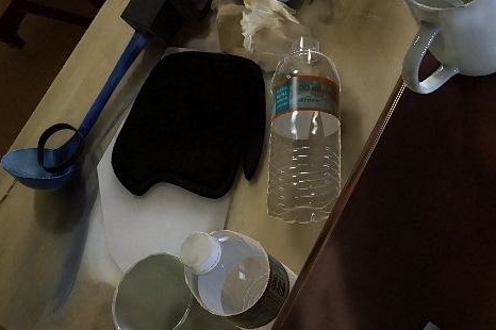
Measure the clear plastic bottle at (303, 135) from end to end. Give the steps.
Actual span ≈ 19.5 cm
Endpoints: (303, 37), (303, 223)
Span in the image = 223 − 37 = 186 px
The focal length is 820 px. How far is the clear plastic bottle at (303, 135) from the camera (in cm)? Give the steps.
Distance from the camera = focal length × actual span / span in the image = 820 × 19.5 / 186 = 86.0 cm
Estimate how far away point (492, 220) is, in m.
0.556
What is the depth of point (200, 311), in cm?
69.5
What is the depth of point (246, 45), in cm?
89.0
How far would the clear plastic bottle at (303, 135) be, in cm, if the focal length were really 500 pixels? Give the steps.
Distance from the camera = focal length × actual span / span in the image = 500 × 19.5 / 186 = 52.4 cm
